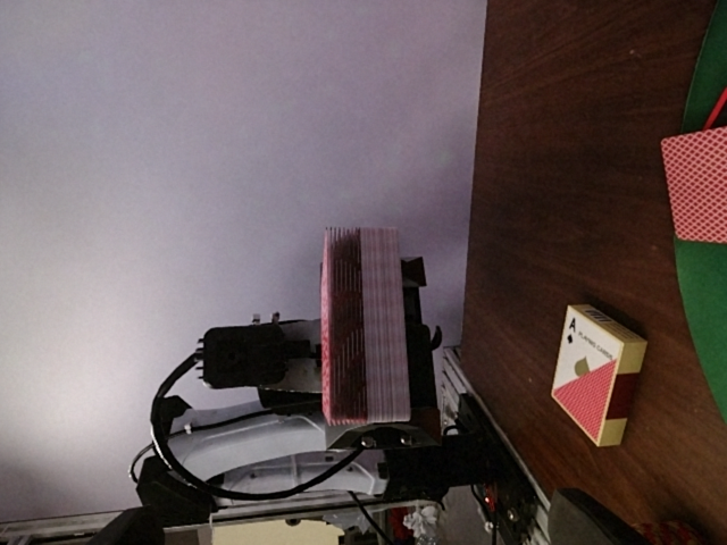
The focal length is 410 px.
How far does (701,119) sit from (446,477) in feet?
1.448

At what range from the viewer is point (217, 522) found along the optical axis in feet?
2.469

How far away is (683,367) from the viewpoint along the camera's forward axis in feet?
0.855

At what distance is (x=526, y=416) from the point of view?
0.463 m

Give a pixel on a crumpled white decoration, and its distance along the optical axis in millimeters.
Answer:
(424, 526), 781 millimeters

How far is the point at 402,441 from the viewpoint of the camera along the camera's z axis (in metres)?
0.226

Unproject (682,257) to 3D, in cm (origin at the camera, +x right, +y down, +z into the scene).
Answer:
(19.9, -1.0, 25.5)

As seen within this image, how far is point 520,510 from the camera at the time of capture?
0.446m

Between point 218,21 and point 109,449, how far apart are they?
715mm

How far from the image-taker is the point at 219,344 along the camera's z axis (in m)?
0.241

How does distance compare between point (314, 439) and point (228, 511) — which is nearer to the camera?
point (314, 439)

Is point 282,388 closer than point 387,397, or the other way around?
point 387,397

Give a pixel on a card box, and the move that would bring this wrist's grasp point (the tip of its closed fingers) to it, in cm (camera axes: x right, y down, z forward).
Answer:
(604, 402), offset (18.2, 4.2, 21.5)

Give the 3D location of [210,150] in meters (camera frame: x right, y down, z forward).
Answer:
(-0.224, -0.179, 0.600)

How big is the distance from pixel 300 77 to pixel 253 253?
0.271 metres

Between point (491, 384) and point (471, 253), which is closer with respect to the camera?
point (491, 384)

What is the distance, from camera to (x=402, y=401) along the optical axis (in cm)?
12.3

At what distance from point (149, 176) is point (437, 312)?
509 mm

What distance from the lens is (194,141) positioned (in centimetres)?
59.4
